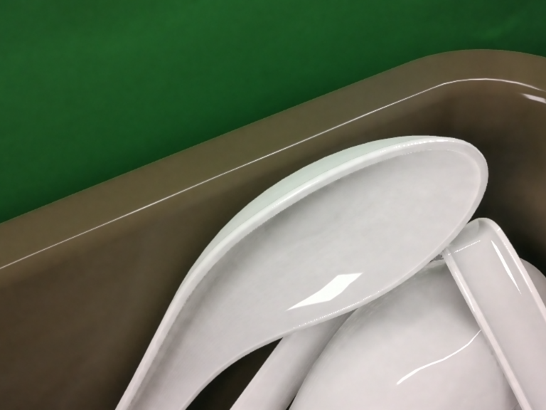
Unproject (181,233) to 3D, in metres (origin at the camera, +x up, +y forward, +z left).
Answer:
(-0.005, 0.136, 0.018)

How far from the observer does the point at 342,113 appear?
0.15m

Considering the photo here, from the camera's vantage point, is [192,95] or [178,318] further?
[192,95]

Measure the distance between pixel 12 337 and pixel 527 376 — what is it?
98mm

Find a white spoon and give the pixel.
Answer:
[375, 193]

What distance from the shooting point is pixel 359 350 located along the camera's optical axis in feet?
0.45

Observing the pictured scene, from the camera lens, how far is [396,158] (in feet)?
0.41

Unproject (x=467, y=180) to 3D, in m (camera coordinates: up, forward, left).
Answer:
(0.004, 0.123, -0.035)

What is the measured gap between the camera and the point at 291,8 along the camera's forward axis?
159mm

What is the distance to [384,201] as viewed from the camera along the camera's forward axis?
13.5cm

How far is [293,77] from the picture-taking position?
173mm

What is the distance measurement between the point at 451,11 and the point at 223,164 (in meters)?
0.09

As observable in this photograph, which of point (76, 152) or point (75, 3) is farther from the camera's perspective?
point (76, 152)

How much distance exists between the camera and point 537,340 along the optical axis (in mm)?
137

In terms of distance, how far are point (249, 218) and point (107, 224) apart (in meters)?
0.03

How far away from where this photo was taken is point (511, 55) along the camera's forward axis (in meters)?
0.16

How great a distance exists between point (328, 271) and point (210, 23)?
0.06m
